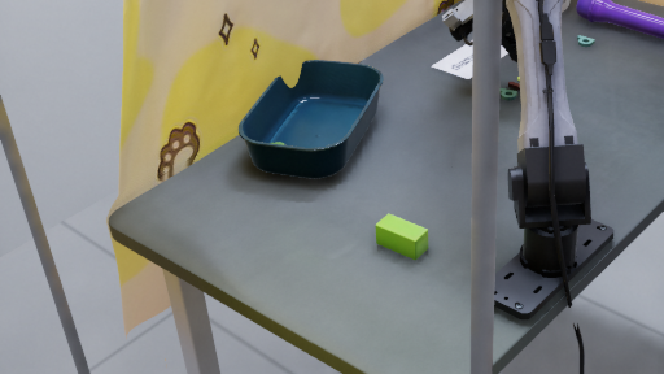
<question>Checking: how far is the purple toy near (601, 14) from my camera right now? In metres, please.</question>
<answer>Its depth is about 1.65 m.</answer>
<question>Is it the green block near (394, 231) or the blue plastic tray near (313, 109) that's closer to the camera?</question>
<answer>The closer one is the green block.</answer>
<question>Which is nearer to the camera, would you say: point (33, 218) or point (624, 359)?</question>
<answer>Point (33, 218), I think.</answer>
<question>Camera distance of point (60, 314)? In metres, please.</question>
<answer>Roughly 1.40 m from the viewpoint.</answer>
